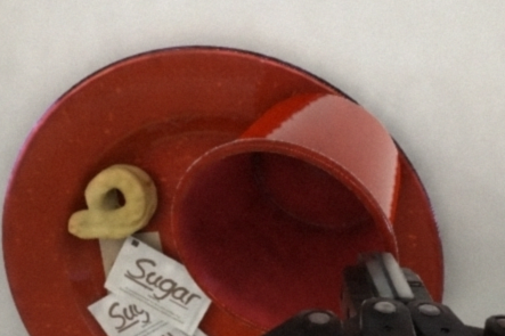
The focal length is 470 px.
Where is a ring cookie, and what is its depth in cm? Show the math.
Pixel: (107, 218)
Edge pixels: (100, 237), (137, 167)
Size in pixels = √((137 - 100)² + (237 - 167)²) = 79 px
Actual size ≈ 4.8 cm
Depth = focal length · actual size / size in pixels = 470 · 4.8 / 79 = 28.6 cm
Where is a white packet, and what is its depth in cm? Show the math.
Pixel: (143, 263)
Edge pixels: (115, 260), (206, 311)
Size in pixels = √((206 - 115)² + (311 - 260)²) = 104 px
Actual size ≈ 6.3 cm
Depth = focal length · actual size / size in pixels = 470 · 6.3 / 104 = 28.5 cm
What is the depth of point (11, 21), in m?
0.268
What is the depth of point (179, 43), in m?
0.257
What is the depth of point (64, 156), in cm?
26.7
